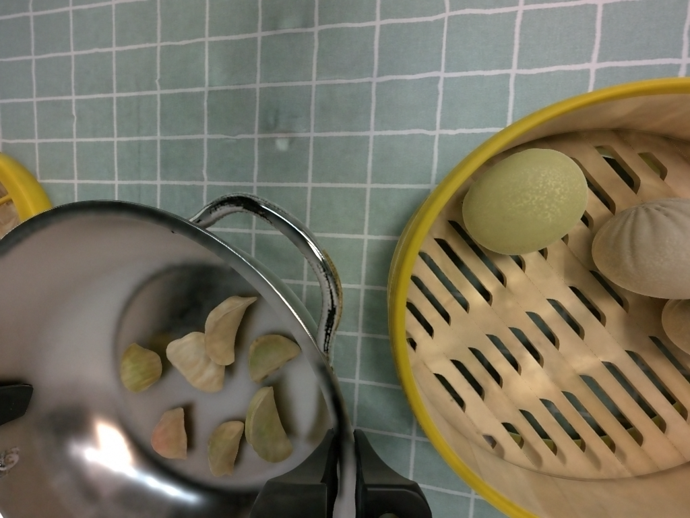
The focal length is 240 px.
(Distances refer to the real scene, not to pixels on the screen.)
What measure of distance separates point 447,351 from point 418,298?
39mm

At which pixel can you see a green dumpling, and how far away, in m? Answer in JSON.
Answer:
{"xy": [271, 442], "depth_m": 0.182}

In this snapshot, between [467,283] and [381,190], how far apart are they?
0.298ft

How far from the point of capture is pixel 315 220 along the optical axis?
0.193 metres

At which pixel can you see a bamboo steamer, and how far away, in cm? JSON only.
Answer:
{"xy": [602, 474], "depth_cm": 14.7}

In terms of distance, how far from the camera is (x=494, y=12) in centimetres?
16.4

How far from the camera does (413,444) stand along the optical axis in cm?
19.1

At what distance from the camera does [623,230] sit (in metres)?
0.114

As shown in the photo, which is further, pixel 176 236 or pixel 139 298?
pixel 139 298

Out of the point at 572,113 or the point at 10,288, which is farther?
the point at 10,288

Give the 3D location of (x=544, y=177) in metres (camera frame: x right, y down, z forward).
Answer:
(0.088, -0.036, 0.106)

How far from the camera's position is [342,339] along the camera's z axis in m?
0.196

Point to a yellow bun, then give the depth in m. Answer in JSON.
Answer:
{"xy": [551, 197], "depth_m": 0.106}

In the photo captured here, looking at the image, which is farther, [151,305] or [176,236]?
[151,305]

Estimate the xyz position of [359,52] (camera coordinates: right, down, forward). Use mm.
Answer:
(11, -155, 181)

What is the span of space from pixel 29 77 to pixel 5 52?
0.039 m

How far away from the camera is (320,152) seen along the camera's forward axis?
0.624 feet

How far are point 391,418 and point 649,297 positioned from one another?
7.18 inches

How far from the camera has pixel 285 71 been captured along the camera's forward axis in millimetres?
191

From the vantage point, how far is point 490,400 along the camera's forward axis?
155mm
